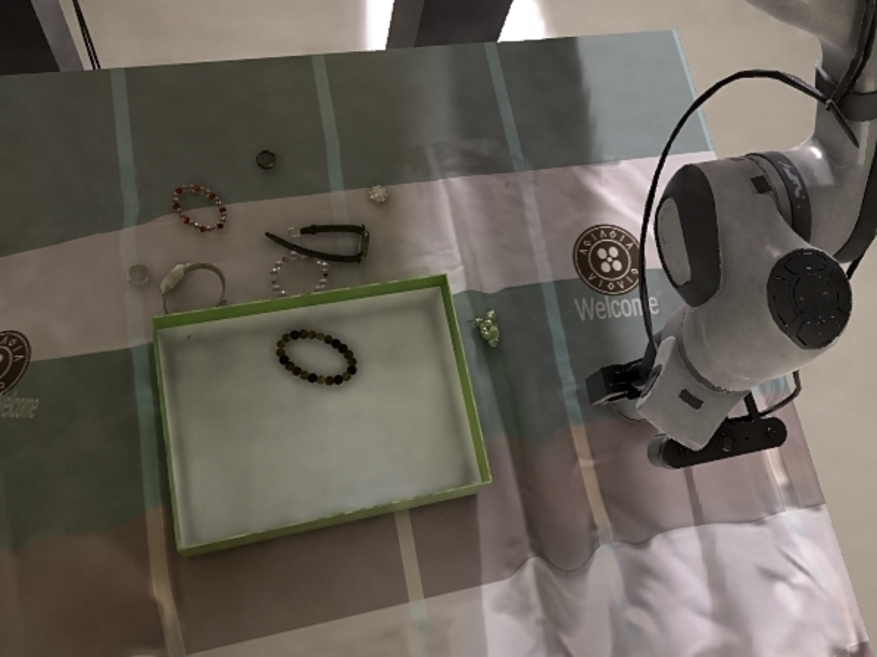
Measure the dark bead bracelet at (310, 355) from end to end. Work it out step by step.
Physical span ≈ 8.3 cm
Edge pixels: (276, 344), (357, 371)
Span in pixels = √((357 - 276)² + (371 - 344)²) = 85 px
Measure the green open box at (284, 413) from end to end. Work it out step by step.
Physical span ≈ 28.8 cm
Edge pixels: (164, 437), (469, 377)
Span in pixels = √((469 - 164)² + (437 - 377)²) = 311 px
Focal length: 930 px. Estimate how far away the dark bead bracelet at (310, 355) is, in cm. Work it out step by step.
Depth = focal length × physical span / span in pixels = 930 × 8.3 / 85 = 90.8 cm
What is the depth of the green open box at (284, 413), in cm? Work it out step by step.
Depth = focal length × physical span / span in pixels = 930 × 28.8 / 311 = 86.1 cm
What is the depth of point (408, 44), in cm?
140.6
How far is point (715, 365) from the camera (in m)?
0.733
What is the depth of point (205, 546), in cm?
78.7
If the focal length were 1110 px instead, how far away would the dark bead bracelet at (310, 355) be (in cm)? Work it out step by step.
Depth = focal length × physical span / span in pixels = 1110 × 8.3 / 85 = 108.4 cm
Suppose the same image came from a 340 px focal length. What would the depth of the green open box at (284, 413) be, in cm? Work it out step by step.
Depth = focal length × physical span / span in pixels = 340 × 28.8 / 311 = 31.5 cm
